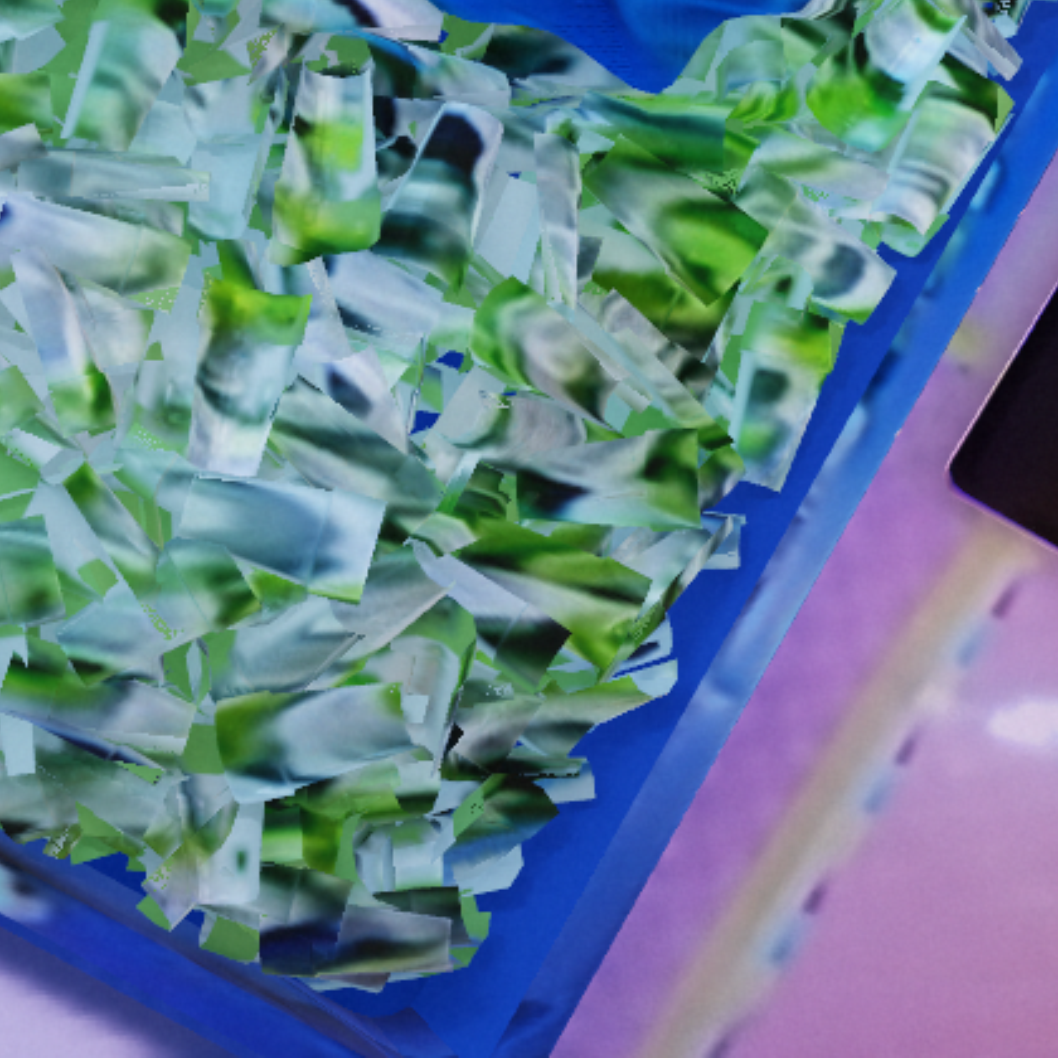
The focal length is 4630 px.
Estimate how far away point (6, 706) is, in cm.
139.3
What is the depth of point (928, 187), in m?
1.506
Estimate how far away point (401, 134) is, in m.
1.477
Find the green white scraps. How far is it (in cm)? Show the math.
Location: (882, 91)
Edges: (852, 37), (921, 92)
Size in pixels = √((921 − 852)² + (92 − 37)²) = 88 px
Actual size ≈ 2.9 cm
Depth = focal length × actual size / size in pixels = 4630 × 2.9 / 88 = 152.6 cm
